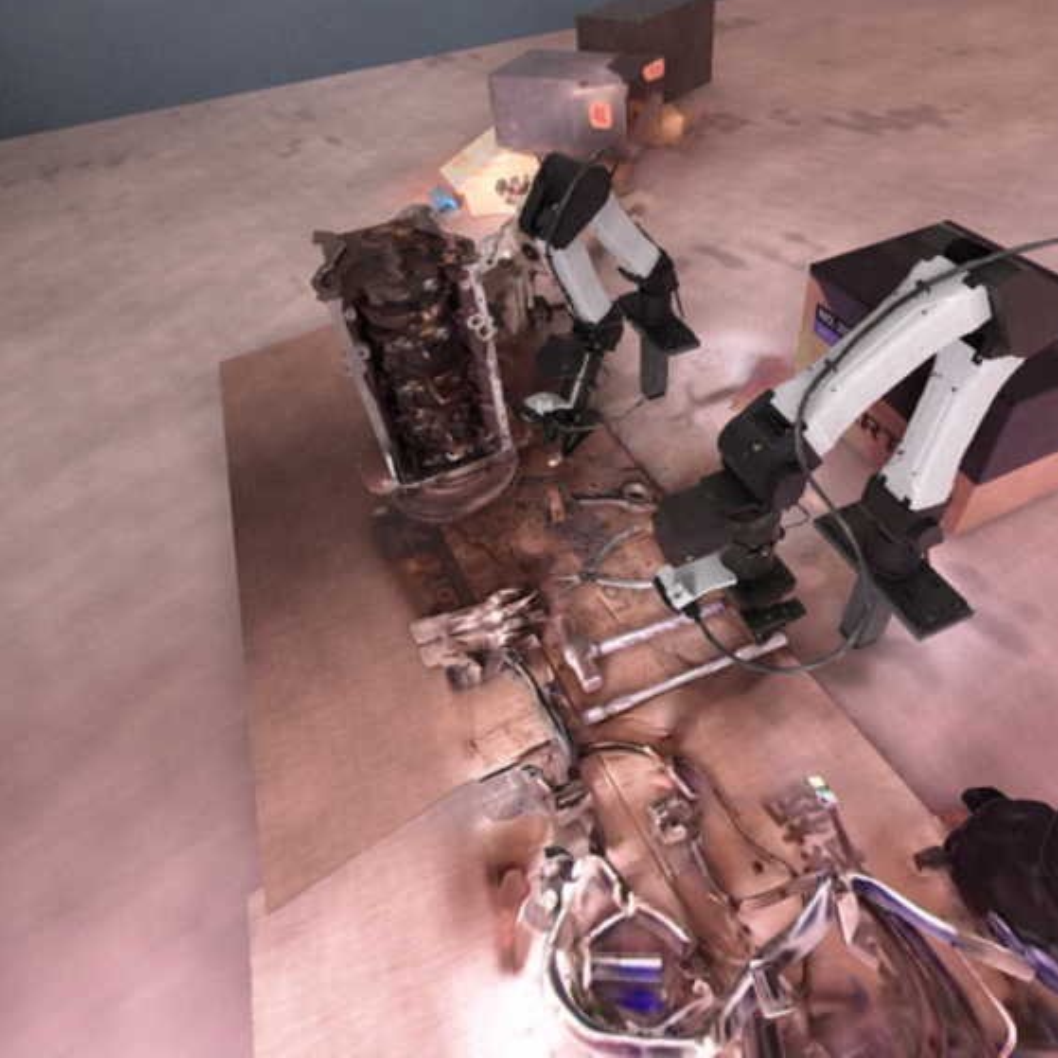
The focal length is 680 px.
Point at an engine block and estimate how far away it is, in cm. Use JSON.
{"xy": [415, 322], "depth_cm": 99.9}
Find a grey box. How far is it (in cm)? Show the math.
Position in the image: (553, 103)
Edges: (490, 99), (662, 108)
Apparent size = sqrt((662 - 490)**2 + (108 - 99)**2) = 172 px
True size ~ 59.4 cm
Distance from the camera = focal length * true size / apparent size = 680 * 59.4 / 172 = 234.8 cm
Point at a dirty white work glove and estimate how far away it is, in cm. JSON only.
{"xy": [485, 659], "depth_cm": 100.6}
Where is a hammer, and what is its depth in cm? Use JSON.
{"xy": [578, 644], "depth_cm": 99.0}
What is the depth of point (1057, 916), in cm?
67.7
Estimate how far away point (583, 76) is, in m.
2.20
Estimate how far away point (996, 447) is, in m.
0.98
